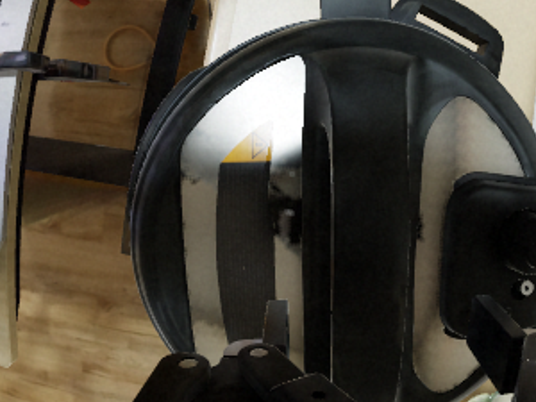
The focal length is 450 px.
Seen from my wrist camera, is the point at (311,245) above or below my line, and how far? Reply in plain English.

Estimate: 1.2 cm up.

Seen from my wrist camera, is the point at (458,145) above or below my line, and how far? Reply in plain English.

Estimate: 6.3 cm up.

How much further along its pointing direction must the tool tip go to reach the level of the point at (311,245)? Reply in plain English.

6.1 cm forward.

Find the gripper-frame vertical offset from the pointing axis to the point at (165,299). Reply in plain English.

The gripper should go 2.1 cm down.

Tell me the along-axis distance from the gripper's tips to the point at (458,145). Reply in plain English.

6.9 cm ahead.

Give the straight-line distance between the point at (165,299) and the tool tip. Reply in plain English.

13.0 cm in a straight line.

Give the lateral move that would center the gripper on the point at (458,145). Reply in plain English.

Looks like 5.2 cm to the right.

